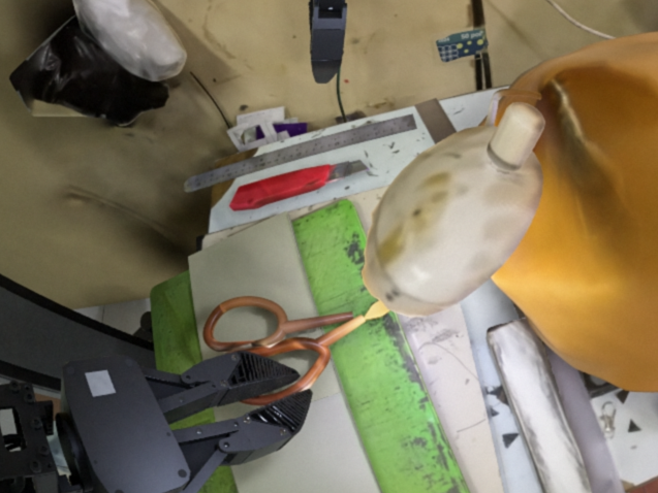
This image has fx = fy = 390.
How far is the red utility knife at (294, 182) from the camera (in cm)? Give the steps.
Real size ≈ 16.7 cm
Opposite edges: (230, 202), (363, 162)
Apparent size = sqrt((363 - 230)^2 + (202 - 162)^2) = 139 px
Depth = focal length * real size / apparent size = 390 * 16.7 / 139 = 46.9 cm
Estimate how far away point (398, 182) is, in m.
0.095
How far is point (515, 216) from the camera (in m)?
0.087
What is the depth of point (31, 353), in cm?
38.4
